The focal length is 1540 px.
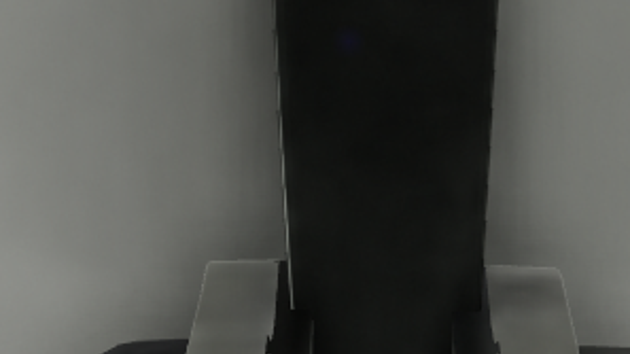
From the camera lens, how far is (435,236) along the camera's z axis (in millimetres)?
89

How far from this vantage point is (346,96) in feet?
0.29

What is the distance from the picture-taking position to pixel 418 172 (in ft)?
0.29

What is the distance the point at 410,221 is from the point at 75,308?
3.0 cm

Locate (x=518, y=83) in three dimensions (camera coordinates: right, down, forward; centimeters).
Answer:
(1.4, -0.6, 10.2)

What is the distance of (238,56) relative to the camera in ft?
0.33

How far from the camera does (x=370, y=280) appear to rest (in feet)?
0.30

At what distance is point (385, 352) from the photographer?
0.301 ft

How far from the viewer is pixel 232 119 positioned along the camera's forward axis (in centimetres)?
10.3

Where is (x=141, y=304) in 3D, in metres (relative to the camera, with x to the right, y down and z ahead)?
(-0.012, 0.009, 0.109)

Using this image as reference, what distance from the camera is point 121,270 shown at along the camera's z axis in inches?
4.23

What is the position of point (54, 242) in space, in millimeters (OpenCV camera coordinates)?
(-18, 4, 107)

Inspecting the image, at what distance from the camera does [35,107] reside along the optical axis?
0.10 m
